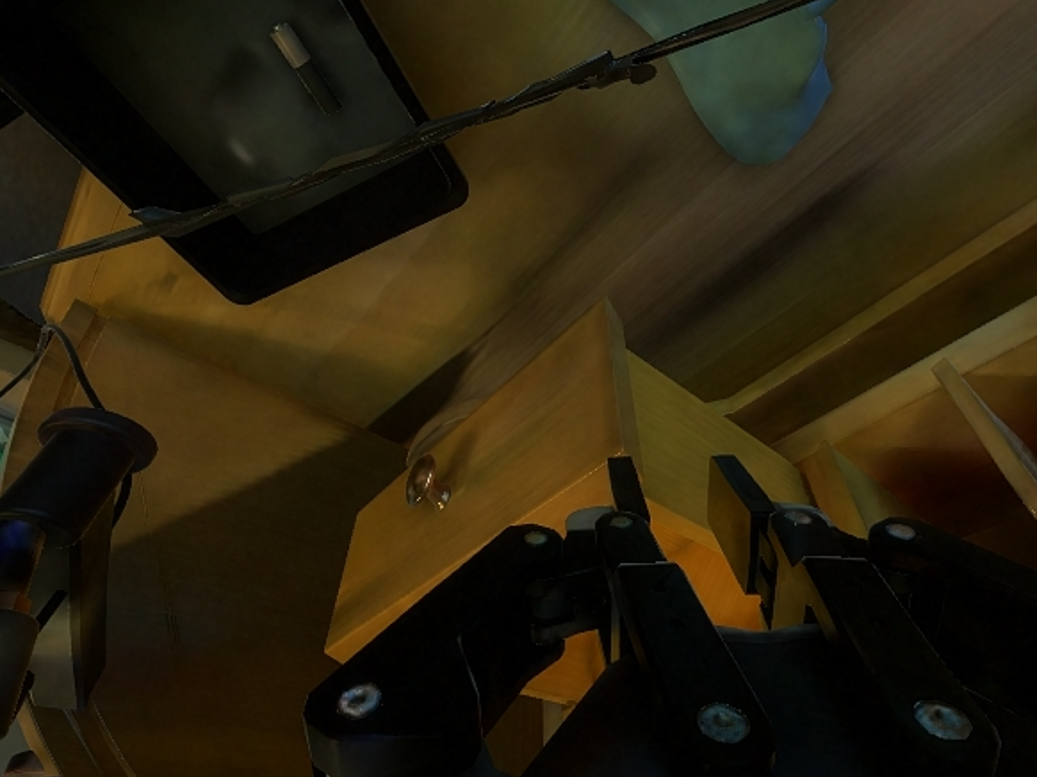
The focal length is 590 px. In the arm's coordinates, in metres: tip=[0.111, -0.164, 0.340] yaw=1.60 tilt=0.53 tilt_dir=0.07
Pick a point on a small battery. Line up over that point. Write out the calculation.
Small battery: pixel (298, 54)
Going straight down, the gripper lands at: (597, 124)
Offset right in the image ≈ -0.154 m
Offset up in the image ≈ 0.045 m
Image right, in the arm's axes = (cos(yaw), sin(yaw)) = (cos(1.60), sin(1.60)) = (-0.029, 1.000)
Image up, in the arm's axes = (-sin(yaw), cos(yaw)) = (-1.000, -0.029)
Move = offset right × image right + offset up × image up = -0.154 × (-0.029, 1.000) + 0.045 × (-1.000, -0.029) = (-0.041, -0.155) m
New position = tip + move = (0.111, -0.164) + (-0.041, -0.155) = (0.070, -0.319) m
Length of the move = √((-0.041)² + (-0.155)²) = 0.160 m
Lined up before moving (within 0.02 m)? 0.160 ≥ 0.02, so no
